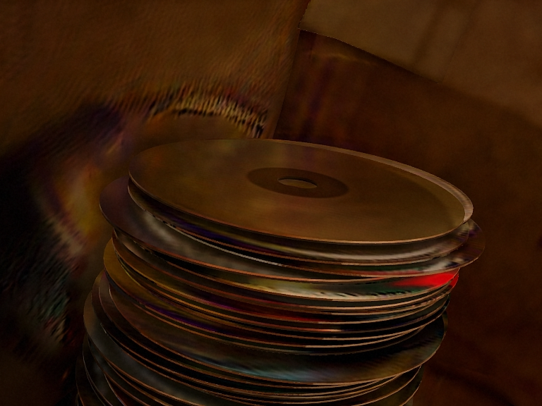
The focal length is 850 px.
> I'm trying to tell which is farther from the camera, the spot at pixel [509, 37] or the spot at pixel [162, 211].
spot at pixel [509, 37]
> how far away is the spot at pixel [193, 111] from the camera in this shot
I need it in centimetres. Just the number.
35.1
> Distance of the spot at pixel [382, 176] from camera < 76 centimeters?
yes
